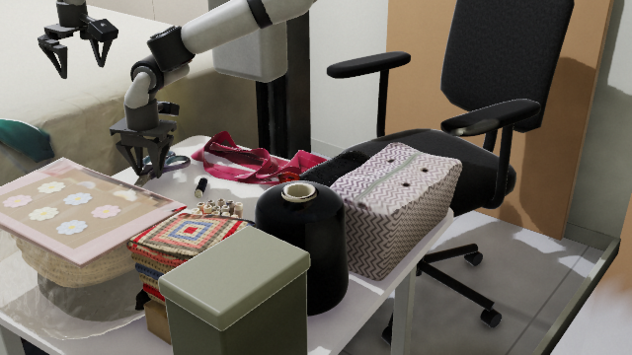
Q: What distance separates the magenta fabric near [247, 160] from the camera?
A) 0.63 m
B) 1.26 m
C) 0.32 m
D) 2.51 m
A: B)
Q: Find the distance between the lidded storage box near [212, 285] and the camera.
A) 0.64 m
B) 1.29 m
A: A)
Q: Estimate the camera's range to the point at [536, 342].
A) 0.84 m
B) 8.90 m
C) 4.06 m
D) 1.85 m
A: D)
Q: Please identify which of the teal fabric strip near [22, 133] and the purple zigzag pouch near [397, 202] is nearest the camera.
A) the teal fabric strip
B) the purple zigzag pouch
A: B)
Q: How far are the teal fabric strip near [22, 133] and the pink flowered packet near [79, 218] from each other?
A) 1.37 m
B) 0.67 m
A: B)
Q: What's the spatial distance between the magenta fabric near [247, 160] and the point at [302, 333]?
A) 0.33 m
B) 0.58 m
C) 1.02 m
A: B)
